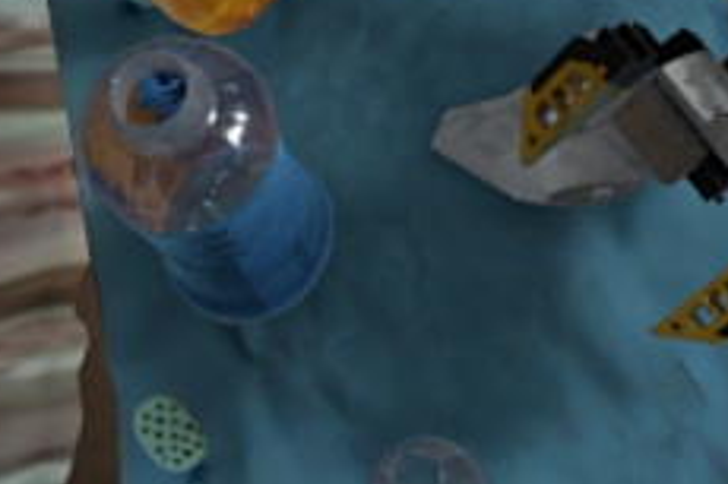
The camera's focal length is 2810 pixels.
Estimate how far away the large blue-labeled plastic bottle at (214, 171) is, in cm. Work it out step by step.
Physical size ≈ 8.0 cm
Edges: (142, 235), (278, 117)
Apparent size = √((278 - 142)² + (235 - 117)²) = 180 px
Depth = focal length · physical size / apparent size = 2810 · 8.0 / 180 = 124.9 cm
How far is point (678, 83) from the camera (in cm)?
121.0
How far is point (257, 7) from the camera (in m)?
1.48
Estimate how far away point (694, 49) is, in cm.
127.4
